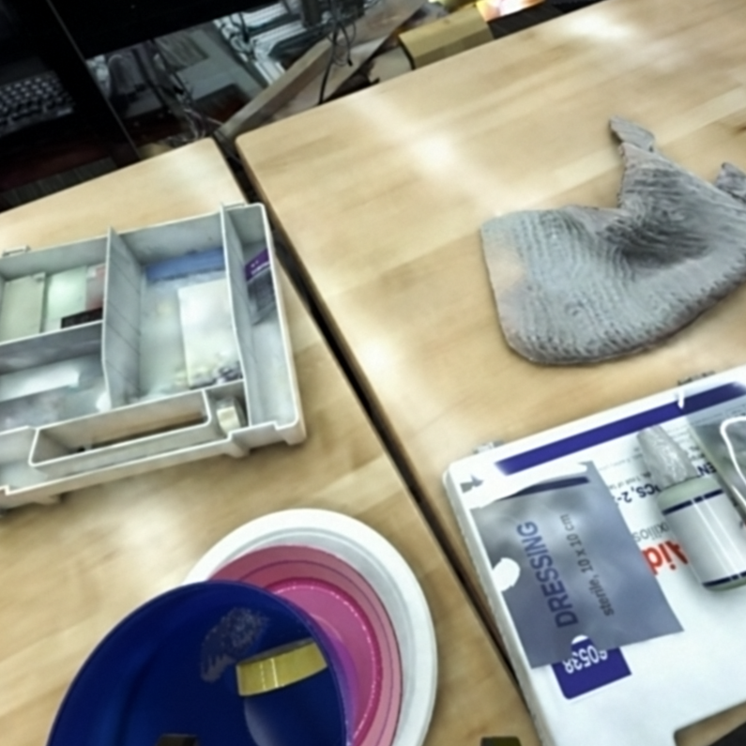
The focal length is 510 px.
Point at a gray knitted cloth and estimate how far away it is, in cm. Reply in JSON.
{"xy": [659, 254], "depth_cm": 39.7}
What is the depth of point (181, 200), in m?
0.488
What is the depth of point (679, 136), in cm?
49.3
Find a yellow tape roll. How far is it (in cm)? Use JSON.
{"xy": [263, 677], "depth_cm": 23.8}
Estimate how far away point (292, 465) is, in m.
0.353
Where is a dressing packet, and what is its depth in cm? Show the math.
Location: (556, 529)
Endpoints: (503, 599), (637, 544)
Apparent size = sqrt((637 - 503)^2 + (599 - 544)^2) = 145 px
Actual size: about 8.3 cm
Depth = focal length * actual size / apparent size = 510 * 8.3 / 145 = 29.2 cm
